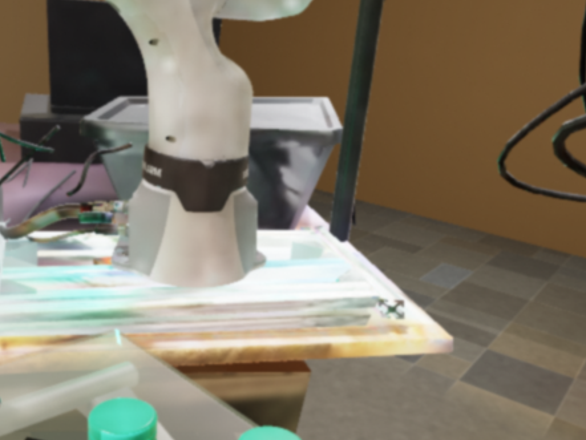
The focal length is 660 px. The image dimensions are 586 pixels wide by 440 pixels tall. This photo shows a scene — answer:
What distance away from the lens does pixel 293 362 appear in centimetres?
80.6

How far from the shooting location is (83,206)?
807 millimetres

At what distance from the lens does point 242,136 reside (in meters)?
0.73

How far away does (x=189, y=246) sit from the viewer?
28.59 inches

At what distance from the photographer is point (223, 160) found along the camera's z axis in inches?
28.23

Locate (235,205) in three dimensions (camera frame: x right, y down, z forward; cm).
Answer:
(-6.6, -1.5, 74.7)

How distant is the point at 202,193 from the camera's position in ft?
2.33

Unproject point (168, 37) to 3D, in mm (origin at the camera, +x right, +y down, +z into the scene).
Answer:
(-122, -173, 659)

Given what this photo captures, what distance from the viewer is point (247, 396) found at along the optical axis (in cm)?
77.1

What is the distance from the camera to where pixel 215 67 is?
2.226 ft

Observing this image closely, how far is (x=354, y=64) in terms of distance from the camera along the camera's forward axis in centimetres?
100.8

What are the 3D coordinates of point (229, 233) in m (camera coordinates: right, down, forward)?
(-0.074, 0.016, 0.746)
